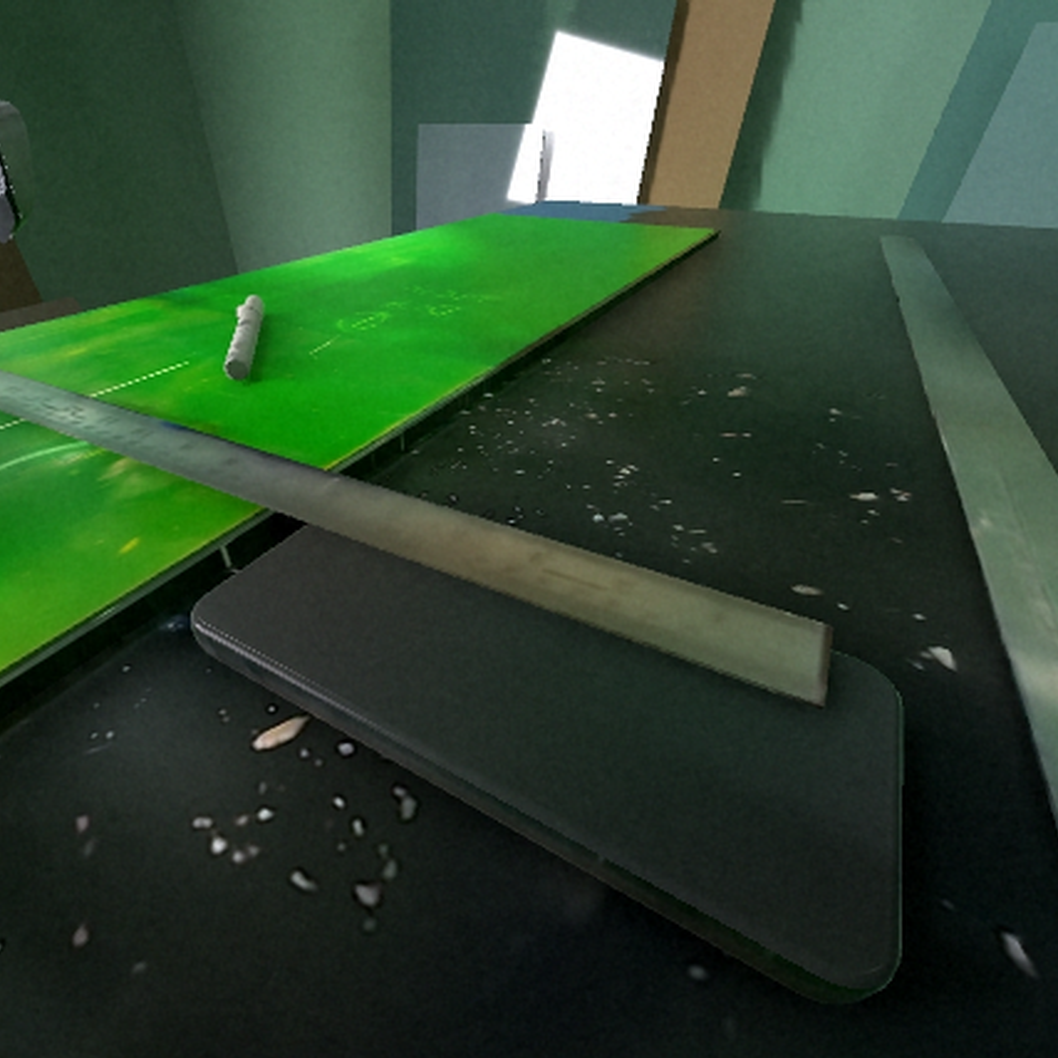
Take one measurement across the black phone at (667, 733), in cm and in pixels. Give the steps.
True span ≈ 16.2 cm
Edges: (305, 525), (901, 868)
Span in pixels = √((901 − 305)² + (868 − 525)²) = 688 px
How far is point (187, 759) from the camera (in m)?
0.125
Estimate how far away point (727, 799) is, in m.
0.105
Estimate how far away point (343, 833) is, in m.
0.111
